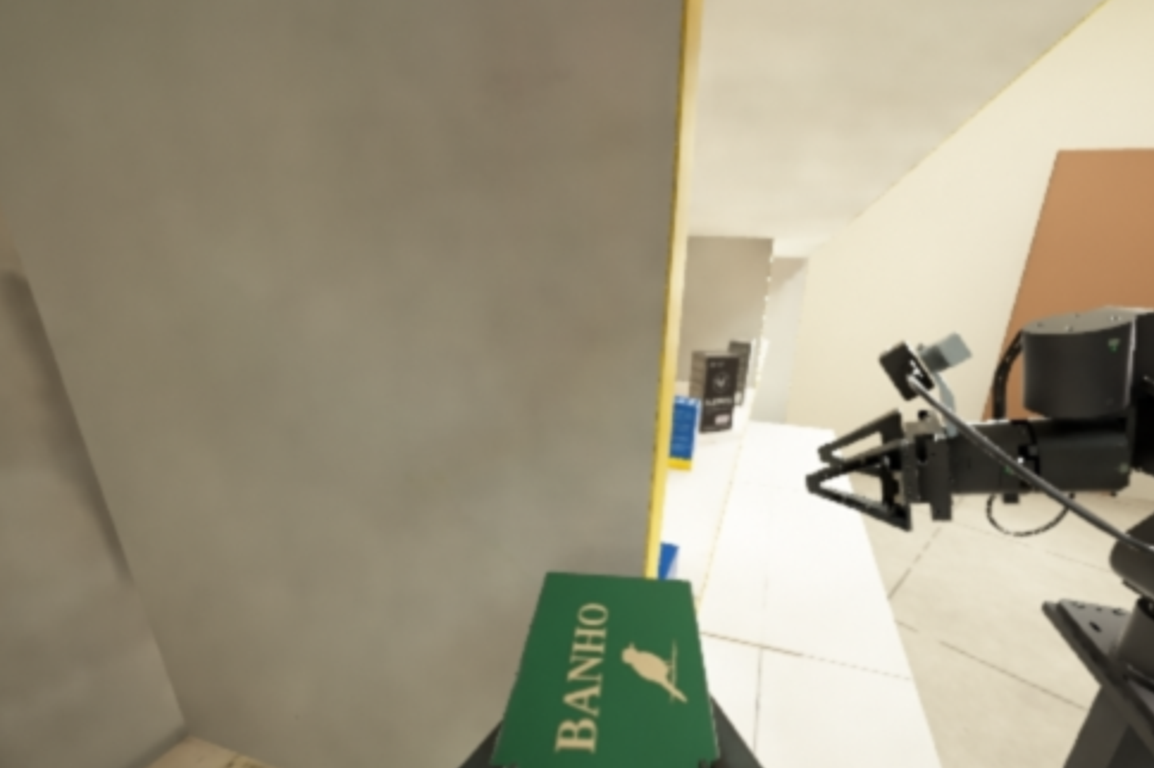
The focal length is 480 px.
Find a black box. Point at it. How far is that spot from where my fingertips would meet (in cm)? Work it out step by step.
Where the fingertips would meet: pixel (613, 720), depth ≈ 8.9 cm
Black box: pixel (718, 389), depth ≈ 67.4 cm
Ahead = object depth - fingertip depth = 67.4 - 8.9 = 58.5 cm
Right of the fingertips ≈ 10.8 cm
Down from the fingertips ≈ -12.1 cm
Distance = √(ahead² + right² + down²) = √(58.5² + 10.8² + (-12.1)²) = 60.7 cm
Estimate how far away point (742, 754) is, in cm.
6.8
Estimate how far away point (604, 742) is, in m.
0.068
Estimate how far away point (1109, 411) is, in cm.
31.3
